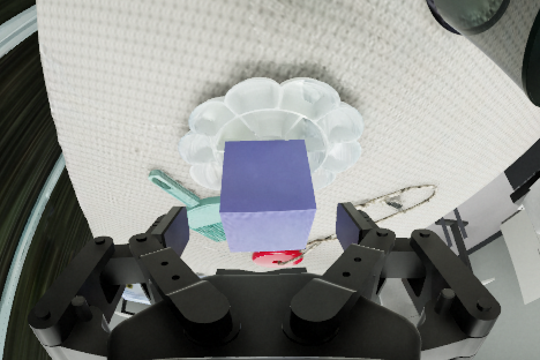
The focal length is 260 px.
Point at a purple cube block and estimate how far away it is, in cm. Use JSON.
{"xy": [252, 178], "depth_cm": 19.7}
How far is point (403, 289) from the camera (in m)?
0.58
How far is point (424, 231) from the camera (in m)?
0.09
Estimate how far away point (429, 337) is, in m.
0.05
